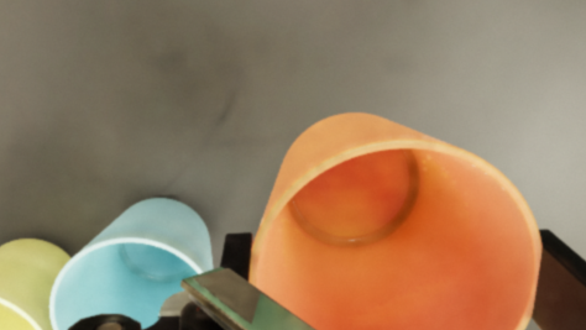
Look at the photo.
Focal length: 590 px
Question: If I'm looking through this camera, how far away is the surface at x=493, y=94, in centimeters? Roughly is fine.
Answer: 33 centimeters

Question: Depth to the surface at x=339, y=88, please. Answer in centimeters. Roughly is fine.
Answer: 33 centimeters

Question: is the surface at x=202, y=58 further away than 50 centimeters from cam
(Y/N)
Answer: N

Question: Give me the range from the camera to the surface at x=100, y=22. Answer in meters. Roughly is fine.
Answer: 0.31 meters

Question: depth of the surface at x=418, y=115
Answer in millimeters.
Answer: 336 millimeters

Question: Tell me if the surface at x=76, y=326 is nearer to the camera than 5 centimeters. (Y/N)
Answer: N

